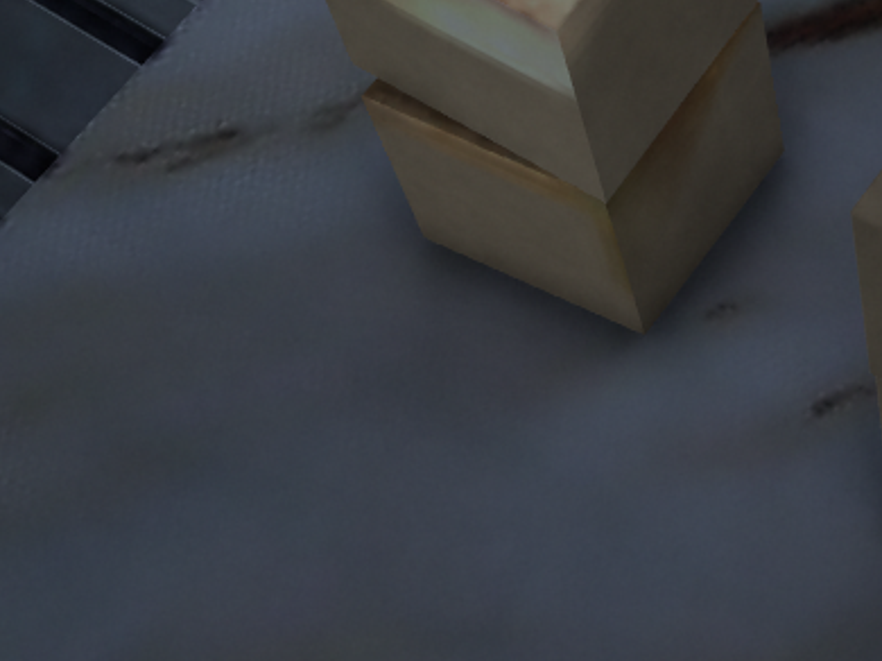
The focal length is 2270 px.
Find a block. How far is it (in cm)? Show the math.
Position in the image: (455, 200)
Opposite edges: (418, 225), (782, 152)
Size in pixels = sqrt((782 - 418)^2 + (225 - 152)^2) = 371 px
True size ≈ 8.5 cm
Depth = focal length * true size / size in pixels = 2270 * 8.5 / 371 = 52.0 cm
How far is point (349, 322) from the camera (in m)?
0.523
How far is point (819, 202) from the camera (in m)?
0.523
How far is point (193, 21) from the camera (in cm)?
57.3
